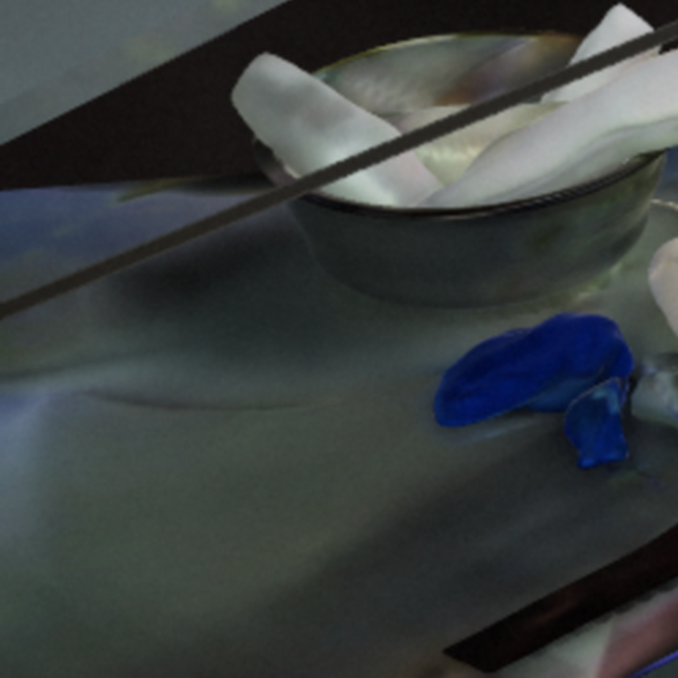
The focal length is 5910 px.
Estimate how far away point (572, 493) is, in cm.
398.5
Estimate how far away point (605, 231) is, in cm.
421.8
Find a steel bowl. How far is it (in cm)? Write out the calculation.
Location: (509, 247)
Endpoints: (314, 259), (647, 220)
Size in the image = sqrt((647 - 314)^2 + (259 - 220)^2) = 335 px
Physical size: about 24.1 cm
Depth = focal length * physical size / size in the image = 5910 * 24.1 / 335 = 425.2 cm
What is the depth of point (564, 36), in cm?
440.3
